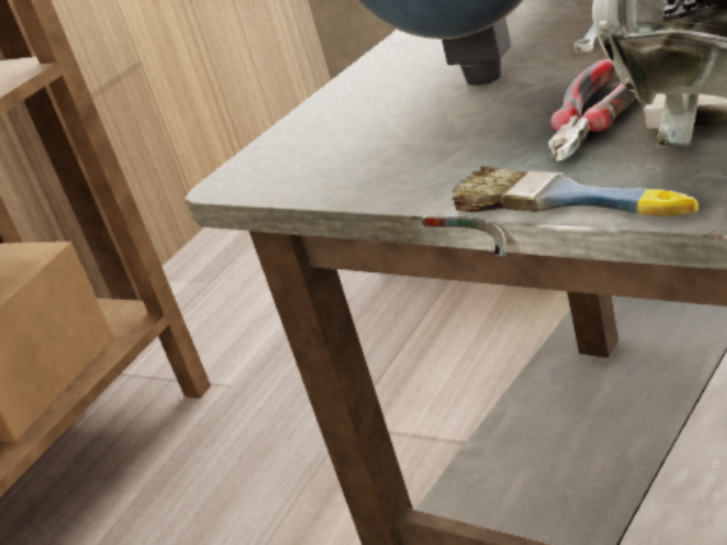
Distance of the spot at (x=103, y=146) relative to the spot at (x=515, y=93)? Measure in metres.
roughly 0.93m
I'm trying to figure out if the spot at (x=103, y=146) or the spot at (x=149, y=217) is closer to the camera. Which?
the spot at (x=103, y=146)
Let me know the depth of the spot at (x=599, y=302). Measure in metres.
roughly 1.72m
